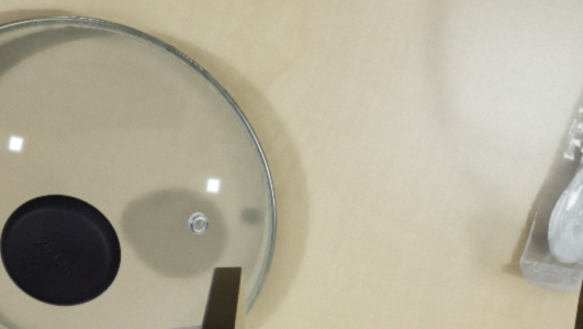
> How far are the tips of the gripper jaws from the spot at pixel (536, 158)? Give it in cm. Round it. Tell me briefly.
About 23 cm.
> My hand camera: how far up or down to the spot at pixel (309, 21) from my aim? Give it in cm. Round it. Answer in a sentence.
Offset is 6 cm up.
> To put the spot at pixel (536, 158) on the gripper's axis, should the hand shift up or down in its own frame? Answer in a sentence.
Go down.
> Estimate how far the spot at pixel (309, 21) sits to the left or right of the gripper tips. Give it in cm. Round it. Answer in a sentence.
My estimate is 2 cm to the left.
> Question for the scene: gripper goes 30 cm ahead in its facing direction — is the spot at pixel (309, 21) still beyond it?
No.
